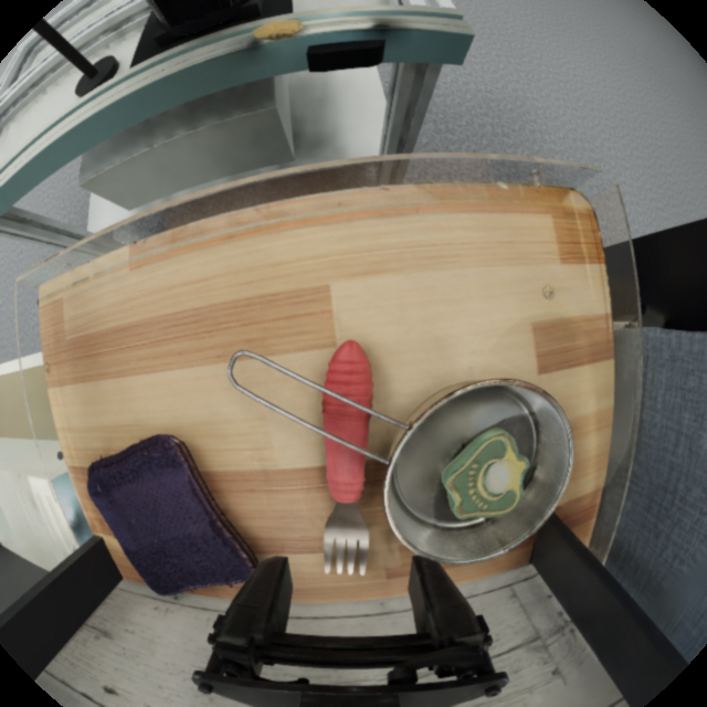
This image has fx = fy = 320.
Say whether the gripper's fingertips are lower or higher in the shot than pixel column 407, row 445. lower
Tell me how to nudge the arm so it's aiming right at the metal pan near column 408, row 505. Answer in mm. 30 mm right, 13 mm up
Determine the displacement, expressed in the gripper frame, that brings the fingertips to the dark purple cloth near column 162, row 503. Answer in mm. 109 mm left, 9 mm up, 30 mm forward
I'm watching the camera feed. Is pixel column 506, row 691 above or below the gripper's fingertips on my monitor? below
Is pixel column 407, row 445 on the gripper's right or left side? right
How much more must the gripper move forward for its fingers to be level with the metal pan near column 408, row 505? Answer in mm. around 39 mm
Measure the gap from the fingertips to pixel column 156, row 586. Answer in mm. around 159 mm
